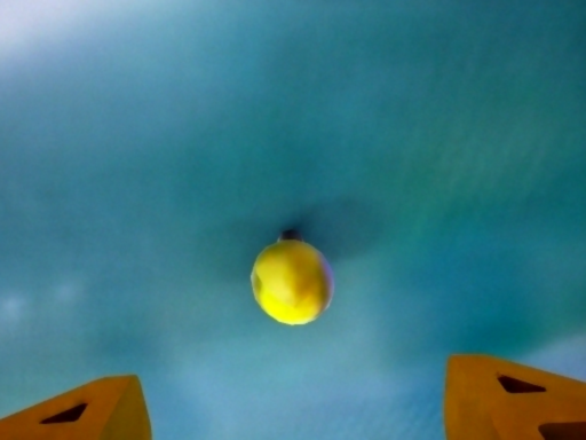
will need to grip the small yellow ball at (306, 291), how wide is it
2.1 cm.
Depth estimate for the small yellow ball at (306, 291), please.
15.0 cm.
